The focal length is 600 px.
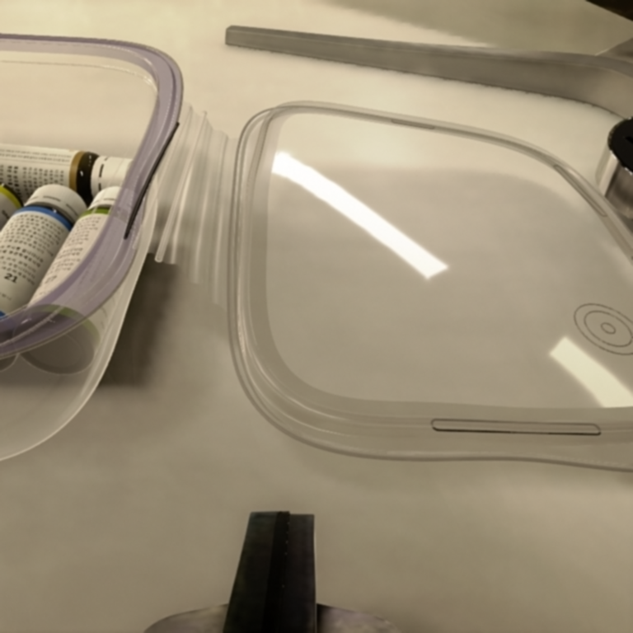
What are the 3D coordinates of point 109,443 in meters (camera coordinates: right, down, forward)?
(-0.059, 0.037, 0.172)

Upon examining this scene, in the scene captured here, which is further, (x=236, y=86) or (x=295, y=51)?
(x=295, y=51)

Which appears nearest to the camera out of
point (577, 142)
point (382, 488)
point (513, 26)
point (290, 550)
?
point (290, 550)

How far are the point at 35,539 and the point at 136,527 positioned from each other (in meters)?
0.025

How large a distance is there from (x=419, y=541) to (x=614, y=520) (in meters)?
0.053

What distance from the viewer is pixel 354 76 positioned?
38.2 cm

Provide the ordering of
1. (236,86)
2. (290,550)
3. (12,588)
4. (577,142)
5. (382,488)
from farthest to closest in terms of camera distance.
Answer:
(236,86)
(577,142)
(382,488)
(12,588)
(290,550)

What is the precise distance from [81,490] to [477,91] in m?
0.322

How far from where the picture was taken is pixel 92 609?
0.455 ft

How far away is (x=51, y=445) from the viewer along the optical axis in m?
0.172

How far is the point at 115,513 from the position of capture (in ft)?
0.513

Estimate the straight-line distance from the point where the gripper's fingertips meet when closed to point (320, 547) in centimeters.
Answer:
4.1

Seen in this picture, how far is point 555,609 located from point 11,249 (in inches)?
7.34

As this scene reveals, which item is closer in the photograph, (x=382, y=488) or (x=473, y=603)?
(x=473, y=603)

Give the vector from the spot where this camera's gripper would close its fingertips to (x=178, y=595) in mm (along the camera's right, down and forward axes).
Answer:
(-26, 19, 29)

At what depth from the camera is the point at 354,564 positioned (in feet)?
0.486

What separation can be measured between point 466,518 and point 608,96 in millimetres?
293

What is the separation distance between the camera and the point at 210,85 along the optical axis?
1.200 feet

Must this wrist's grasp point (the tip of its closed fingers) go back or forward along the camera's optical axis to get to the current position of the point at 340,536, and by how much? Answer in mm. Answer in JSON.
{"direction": "forward", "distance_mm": 41}

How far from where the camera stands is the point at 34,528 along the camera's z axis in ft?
0.502

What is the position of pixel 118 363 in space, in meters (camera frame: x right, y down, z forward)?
(-0.065, 0.015, 0.196)

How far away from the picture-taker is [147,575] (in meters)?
0.145

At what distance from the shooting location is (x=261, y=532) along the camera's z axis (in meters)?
0.102

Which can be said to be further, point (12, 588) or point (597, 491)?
point (597, 491)

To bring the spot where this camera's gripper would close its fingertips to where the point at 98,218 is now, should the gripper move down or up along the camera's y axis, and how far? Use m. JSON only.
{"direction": "up", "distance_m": 0.080}

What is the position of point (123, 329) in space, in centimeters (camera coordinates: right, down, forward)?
(-6.7, 0.4, 20.7)

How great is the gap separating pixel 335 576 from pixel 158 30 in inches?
16.35
